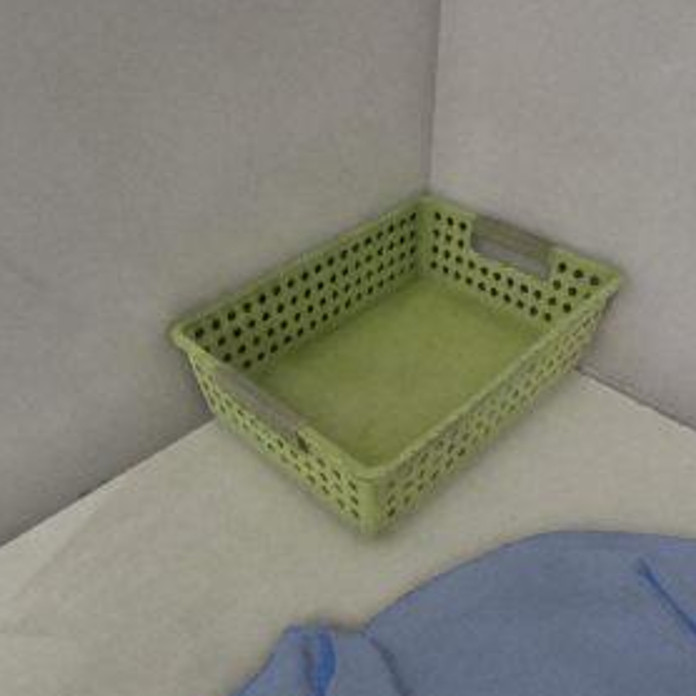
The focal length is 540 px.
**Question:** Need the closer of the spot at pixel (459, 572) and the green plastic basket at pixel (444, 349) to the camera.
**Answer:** spot at pixel (459, 572)

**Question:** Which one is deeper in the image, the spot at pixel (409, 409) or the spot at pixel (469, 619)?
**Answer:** spot at pixel (409, 409)

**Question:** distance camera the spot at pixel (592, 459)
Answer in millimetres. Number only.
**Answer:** 391

